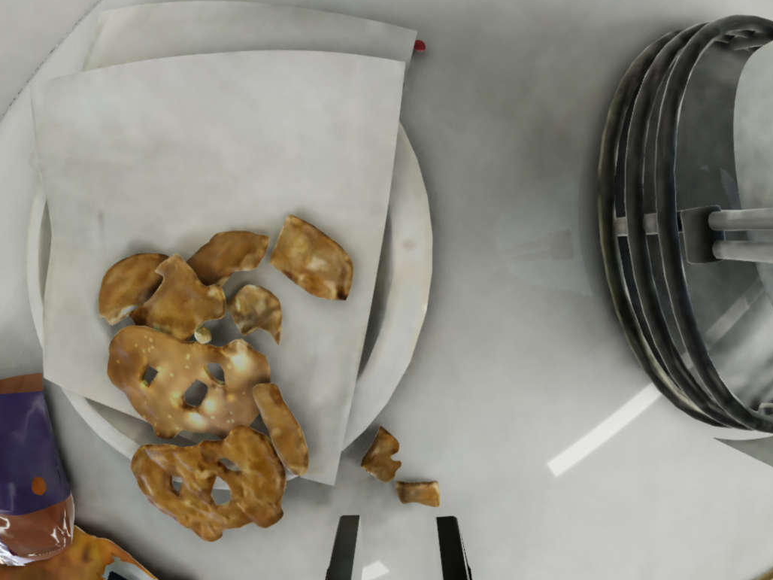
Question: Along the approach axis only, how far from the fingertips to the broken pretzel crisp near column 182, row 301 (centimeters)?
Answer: 1 centimeter

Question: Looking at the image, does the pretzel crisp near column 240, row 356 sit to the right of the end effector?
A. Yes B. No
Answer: B

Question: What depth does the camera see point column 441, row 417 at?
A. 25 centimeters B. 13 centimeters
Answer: B

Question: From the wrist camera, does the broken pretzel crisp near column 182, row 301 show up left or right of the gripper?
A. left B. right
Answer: A

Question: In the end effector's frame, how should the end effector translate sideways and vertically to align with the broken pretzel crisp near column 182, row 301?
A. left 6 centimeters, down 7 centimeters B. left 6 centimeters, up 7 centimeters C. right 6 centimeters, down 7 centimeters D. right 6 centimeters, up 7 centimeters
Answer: B

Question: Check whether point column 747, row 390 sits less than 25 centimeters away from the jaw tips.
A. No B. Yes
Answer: B

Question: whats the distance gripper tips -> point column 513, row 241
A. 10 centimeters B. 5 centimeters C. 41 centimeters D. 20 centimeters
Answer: A

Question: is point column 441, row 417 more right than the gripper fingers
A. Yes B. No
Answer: A

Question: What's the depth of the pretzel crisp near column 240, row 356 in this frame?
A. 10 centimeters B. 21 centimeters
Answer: A

